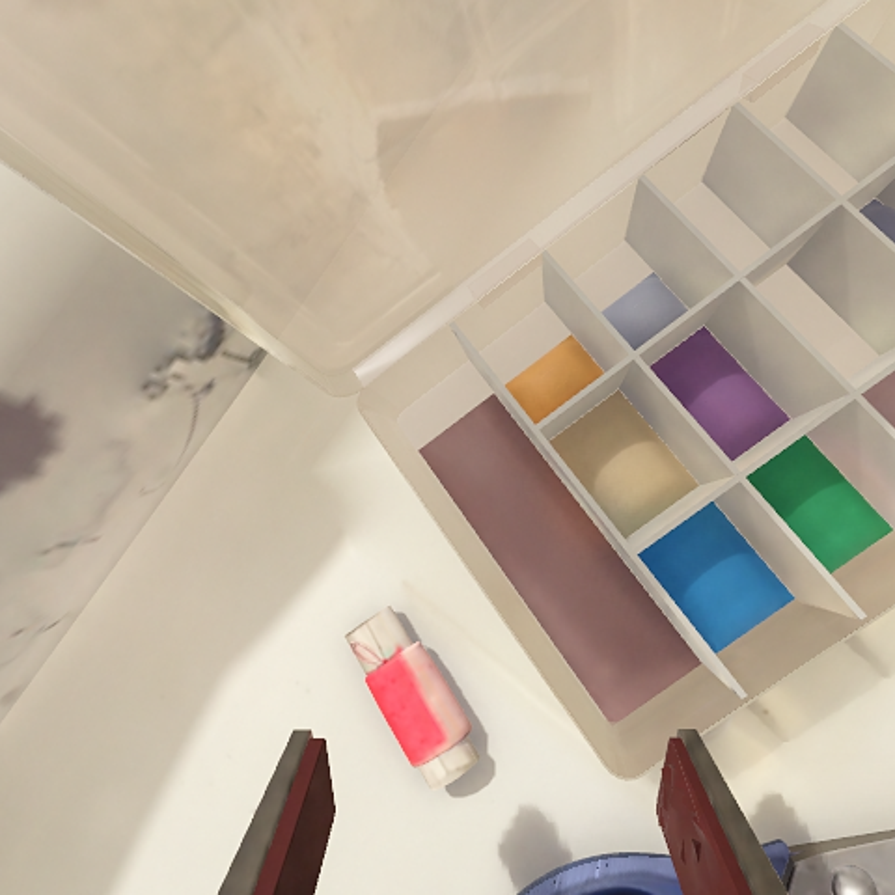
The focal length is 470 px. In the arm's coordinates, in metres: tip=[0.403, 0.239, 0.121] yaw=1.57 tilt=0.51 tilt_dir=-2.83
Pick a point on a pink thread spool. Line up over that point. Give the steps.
Pink thread spool: at (440, 763)
Going straight down, the gripper lands at: (515, 682)
Error right in the image ≈ -0.021 m
Error up in the image ≈ -0.020 m
Image right, in the arm's axes = (cos(yaw), sin(yaw)) = (cos(1.57), sin(1.57)) = (0.001, 1.000)
Image up, in the arm's axes = (-sin(yaw), cos(yaw)) = (-1.000, 0.001)
Move = error right × image right + error up × image up = -0.021 × (0.001, 1.000) + (-0.020) × (-1.000, 0.001) = (0.020, -0.021) m
Target = tip + move = (0.403, 0.239) + (0.020, -0.021) = (0.423, 0.218) m
Length of the move = √(0.020² + (-0.021)²) = 0.029 m
Lined up to begin with (within 0.02 m)? 0.029 ≥ 0.02, so no
